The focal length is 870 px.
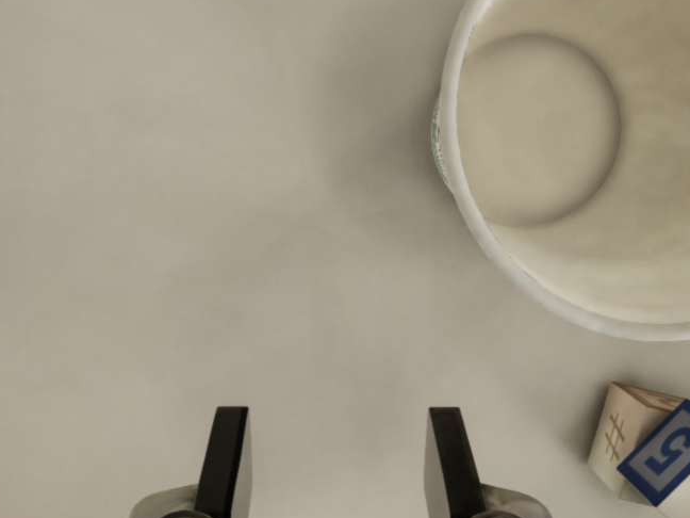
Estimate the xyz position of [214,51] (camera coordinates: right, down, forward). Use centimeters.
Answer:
(-4.1, -6.5, 27.3)

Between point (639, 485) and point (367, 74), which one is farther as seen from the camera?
point (367, 74)

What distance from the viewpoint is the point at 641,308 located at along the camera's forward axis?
0.184 meters

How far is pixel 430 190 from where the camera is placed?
0.923 feet

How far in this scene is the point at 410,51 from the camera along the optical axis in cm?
27.6

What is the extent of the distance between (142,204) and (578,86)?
14.2cm

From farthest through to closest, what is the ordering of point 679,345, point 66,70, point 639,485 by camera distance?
point 679,345, point 66,70, point 639,485

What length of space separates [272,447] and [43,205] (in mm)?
109

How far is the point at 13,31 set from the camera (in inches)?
10.58

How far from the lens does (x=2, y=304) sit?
0.913 feet

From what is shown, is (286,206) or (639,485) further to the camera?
(286,206)

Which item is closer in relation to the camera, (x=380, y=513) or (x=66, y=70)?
(x=66, y=70)

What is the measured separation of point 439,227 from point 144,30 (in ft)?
0.368

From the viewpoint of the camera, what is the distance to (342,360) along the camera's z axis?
286 millimetres

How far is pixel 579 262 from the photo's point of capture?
22.5cm

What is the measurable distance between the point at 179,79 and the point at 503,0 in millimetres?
110

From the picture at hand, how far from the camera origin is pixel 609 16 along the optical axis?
0.241 meters

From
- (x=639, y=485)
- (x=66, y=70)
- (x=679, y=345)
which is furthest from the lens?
(x=679, y=345)

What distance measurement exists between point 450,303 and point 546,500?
0.250ft

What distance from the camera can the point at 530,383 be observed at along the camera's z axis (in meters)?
0.290

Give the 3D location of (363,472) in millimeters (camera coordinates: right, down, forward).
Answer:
(6, 72, 291)

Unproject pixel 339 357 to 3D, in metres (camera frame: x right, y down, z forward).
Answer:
(-0.002, 0.033, 0.286)

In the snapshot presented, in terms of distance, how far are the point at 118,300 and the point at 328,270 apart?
0.069 metres
